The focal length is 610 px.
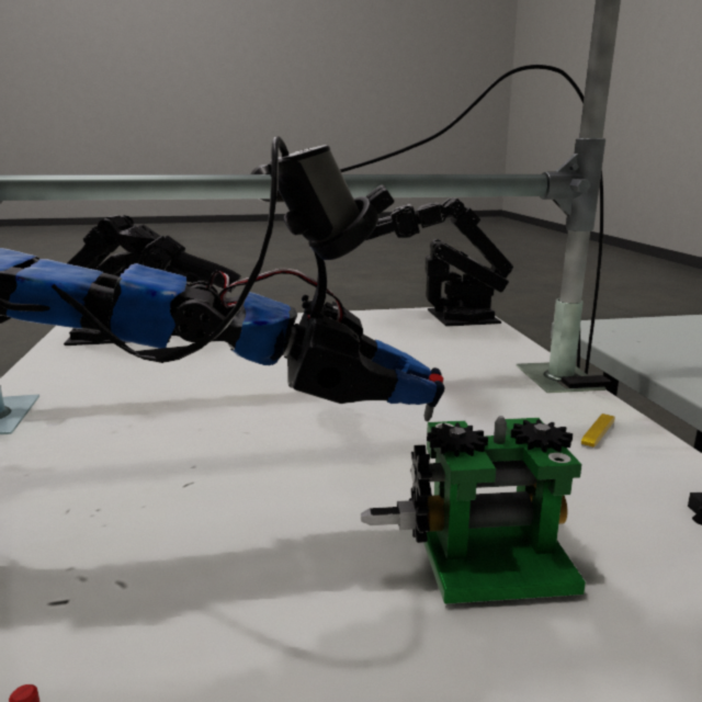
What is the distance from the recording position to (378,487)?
1.786 ft

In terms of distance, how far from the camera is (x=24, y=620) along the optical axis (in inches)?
15.43

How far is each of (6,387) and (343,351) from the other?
23.20 inches

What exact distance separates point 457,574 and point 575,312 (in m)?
0.450

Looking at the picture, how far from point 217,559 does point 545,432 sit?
0.828ft

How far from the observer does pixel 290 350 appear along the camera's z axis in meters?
0.392

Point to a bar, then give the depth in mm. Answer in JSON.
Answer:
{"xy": [597, 433], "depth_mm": 626}

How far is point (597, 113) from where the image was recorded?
0.684 metres

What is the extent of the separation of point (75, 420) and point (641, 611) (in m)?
0.576

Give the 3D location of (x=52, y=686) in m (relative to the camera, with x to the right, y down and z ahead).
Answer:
(-0.168, 0.188, 0.344)

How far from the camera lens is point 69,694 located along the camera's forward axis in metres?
0.338

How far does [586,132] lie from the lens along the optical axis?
69.4 cm

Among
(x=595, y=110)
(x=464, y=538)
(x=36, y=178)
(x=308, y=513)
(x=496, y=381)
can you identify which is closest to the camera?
(x=464, y=538)

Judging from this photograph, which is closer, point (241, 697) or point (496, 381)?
point (241, 697)

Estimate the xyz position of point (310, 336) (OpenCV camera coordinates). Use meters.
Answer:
(-0.024, -0.009, 0.372)

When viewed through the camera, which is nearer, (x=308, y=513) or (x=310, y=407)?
(x=308, y=513)

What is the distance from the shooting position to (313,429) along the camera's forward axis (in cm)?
65.7

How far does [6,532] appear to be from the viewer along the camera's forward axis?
482 millimetres
